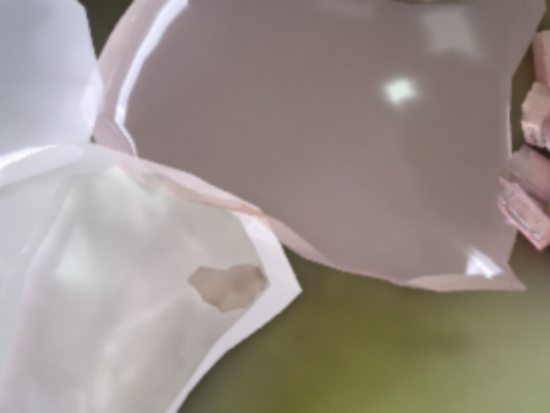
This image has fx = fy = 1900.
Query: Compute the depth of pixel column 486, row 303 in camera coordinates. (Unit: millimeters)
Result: Roughly 942 mm.
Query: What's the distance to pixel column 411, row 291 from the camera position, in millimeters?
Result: Roughly 953 mm.
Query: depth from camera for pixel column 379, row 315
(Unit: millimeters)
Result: Roughly 953 mm.
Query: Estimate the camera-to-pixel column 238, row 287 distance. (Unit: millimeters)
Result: Roughly 955 mm.
